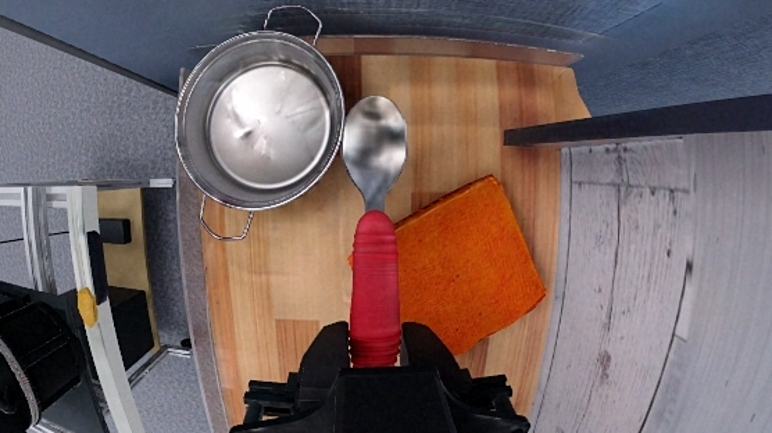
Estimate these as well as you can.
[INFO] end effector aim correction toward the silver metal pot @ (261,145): 68 millimetres left, then 83 millimetres up
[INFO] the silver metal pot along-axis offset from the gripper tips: 83 millimetres
